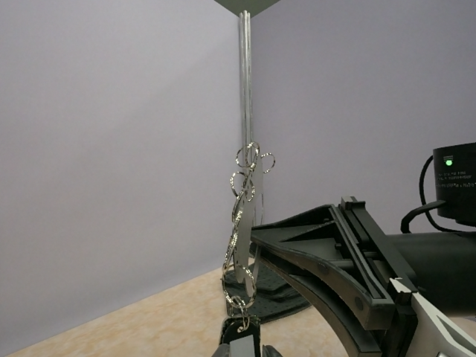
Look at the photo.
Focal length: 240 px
How much lateral travel brings the tool tip in line with the grey metal plate at [249, 190]?
Answer:
0.5 cm right.
Shift the hand to face the spot at pixel [378, 236]: how much over and up or down?
Answer:
9.2 cm right and 1.8 cm up.
In the approach direction, what's the distance between the fingertips and the grey metal plate at [249, 190]?
Answer:
Approximately 8.4 cm.
